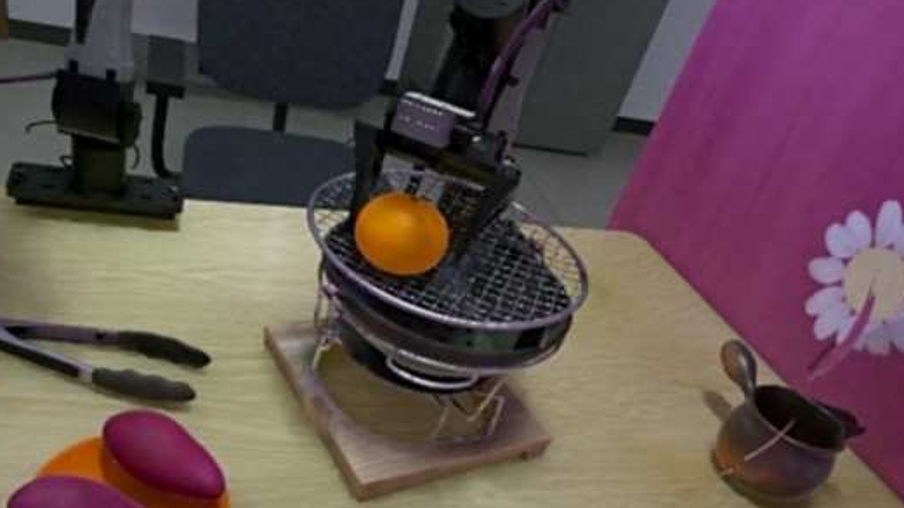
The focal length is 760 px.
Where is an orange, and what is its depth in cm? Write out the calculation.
Location: (382, 234)
Endpoints: (355, 233), (447, 233)
Span in pixels = 447 - 355 = 92 px
Real span ≈ 7.3 cm
Distance from the camera = focal length * real span / span in pixels = 760 * 7.3 / 92 = 60.3 cm
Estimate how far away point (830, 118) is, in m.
0.91
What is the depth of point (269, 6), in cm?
169.0
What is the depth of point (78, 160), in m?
0.87
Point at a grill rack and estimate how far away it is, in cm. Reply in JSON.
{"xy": [320, 191], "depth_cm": 70.5}
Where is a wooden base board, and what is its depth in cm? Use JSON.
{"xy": [373, 479], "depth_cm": 65.2}
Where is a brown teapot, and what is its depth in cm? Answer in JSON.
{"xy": [795, 477], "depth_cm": 73.8}
